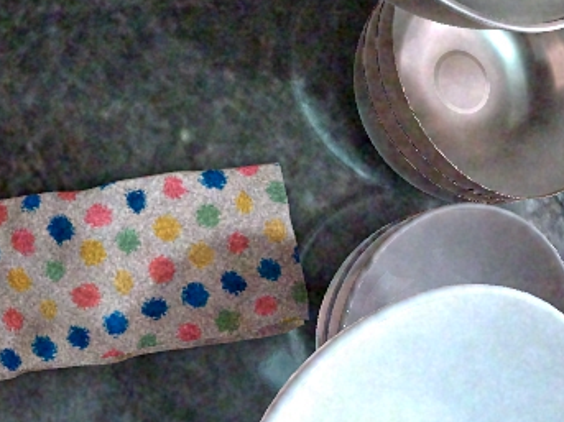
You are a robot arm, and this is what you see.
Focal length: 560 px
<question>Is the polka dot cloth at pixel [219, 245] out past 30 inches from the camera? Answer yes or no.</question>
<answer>no</answer>
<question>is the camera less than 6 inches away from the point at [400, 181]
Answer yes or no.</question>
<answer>no</answer>
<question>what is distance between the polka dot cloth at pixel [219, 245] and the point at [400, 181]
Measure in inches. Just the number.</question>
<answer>5</answer>
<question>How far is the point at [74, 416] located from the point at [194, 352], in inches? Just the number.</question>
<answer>3</answer>
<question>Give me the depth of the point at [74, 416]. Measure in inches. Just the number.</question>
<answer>11</answer>
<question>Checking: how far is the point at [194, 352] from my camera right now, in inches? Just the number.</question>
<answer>12</answer>
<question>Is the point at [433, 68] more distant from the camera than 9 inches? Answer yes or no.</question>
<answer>yes</answer>
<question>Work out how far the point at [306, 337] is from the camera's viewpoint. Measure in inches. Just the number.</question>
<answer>13</answer>
